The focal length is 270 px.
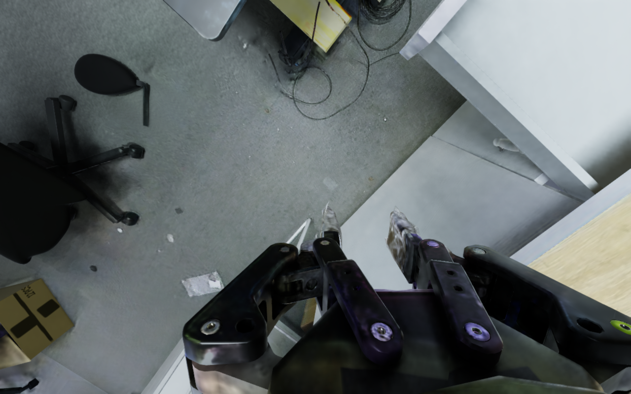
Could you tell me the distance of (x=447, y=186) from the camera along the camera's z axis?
0.664 metres

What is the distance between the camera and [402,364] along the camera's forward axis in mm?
70

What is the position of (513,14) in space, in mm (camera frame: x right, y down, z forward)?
(261, -241, 359)

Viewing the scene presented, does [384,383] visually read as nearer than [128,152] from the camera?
Yes

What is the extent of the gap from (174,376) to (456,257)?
4.128ft

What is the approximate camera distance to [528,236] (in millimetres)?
382

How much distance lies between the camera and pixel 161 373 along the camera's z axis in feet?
3.780

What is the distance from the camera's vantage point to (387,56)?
1065 mm

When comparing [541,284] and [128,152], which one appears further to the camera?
[128,152]

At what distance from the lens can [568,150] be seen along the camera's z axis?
15.87 inches

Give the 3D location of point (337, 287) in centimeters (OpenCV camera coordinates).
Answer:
(0.7, 3.0, 9.0)

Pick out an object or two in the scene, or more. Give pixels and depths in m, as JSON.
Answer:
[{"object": "chair", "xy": [43, 216], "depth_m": 0.968}]

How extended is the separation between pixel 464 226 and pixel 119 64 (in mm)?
1445

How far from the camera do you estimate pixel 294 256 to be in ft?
0.383

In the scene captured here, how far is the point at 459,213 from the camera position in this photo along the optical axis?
21.73 inches

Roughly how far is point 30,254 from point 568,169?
159.7 cm

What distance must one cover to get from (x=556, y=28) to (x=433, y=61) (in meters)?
0.160

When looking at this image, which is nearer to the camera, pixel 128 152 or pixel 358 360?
pixel 358 360
